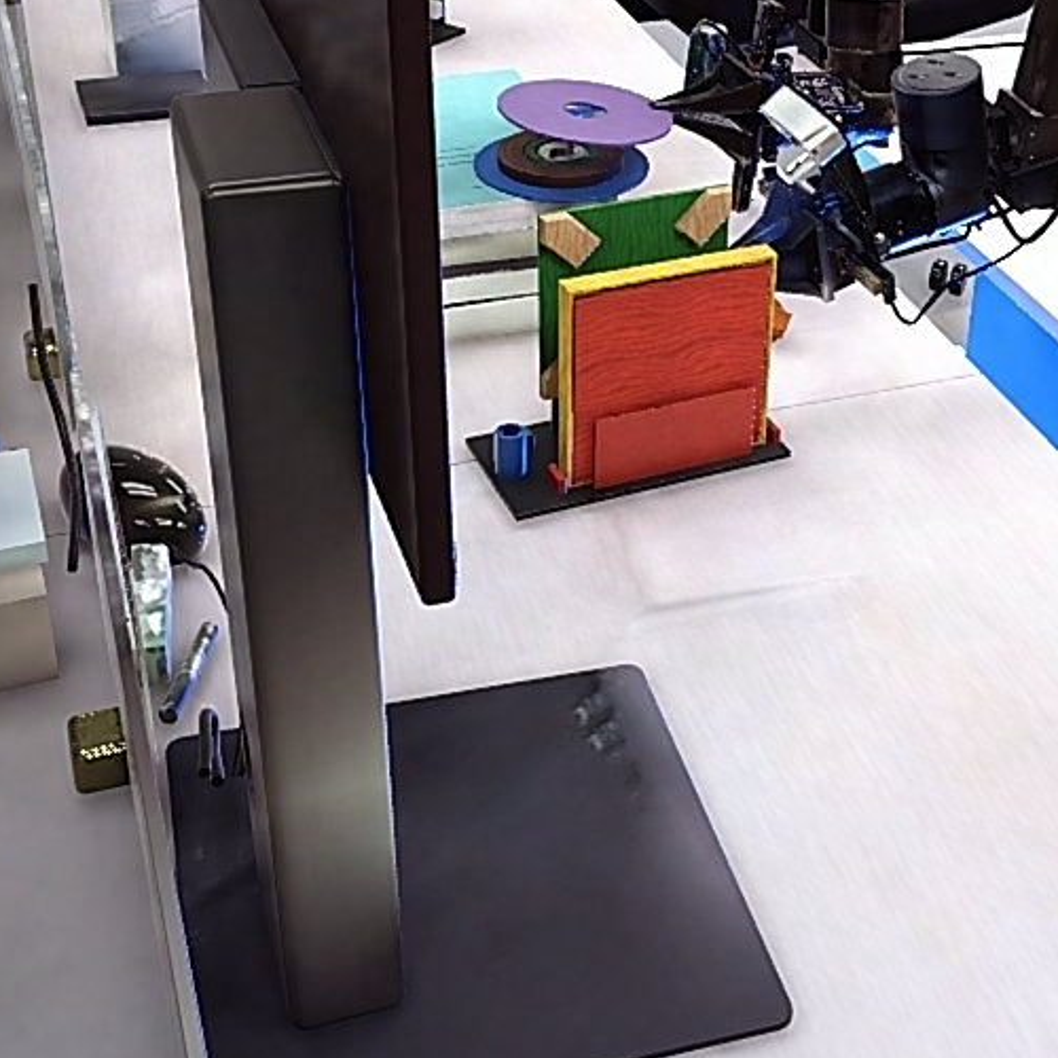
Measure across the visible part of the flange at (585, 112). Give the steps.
Real size ≈ 12.9 cm
Opposite edges: (497, 104), (672, 121)
Apparent size = sqrt((672 - 497)^2 + (121 - 104)^2) = 176 px
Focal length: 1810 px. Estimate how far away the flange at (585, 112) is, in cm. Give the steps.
Distance from the camera = focal length * real size / apparent size = 1810 * 12.9 / 176 = 132.7 cm
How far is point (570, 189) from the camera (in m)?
1.307
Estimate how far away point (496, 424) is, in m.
1.208
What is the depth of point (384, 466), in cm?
62.7
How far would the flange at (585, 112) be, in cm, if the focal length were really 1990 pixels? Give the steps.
Distance from the camera = focal length * real size / apparent size = 1990 * 12.9 / 176 = 145.9 cm
